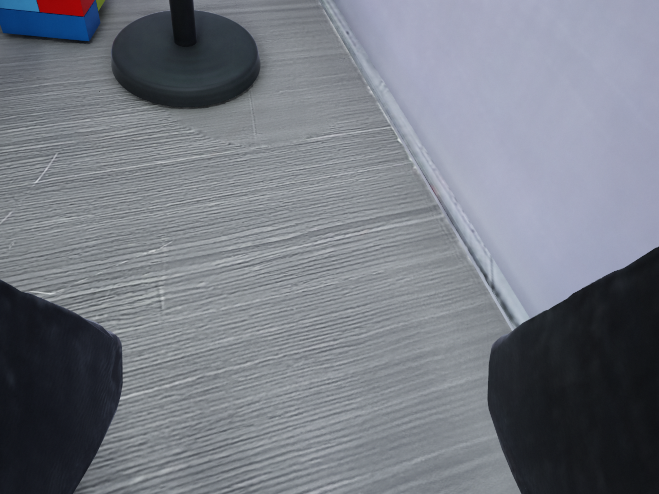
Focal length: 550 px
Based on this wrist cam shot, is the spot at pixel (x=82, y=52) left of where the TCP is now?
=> Yep.
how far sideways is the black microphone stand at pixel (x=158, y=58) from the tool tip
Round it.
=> Left 12cm.
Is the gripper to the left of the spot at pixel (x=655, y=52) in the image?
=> Yep.
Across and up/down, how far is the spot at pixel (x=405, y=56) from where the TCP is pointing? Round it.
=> Right 7cm, up 2cm.
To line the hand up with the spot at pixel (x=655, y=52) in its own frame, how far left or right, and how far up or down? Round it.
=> Right 16cm, up 3cm.
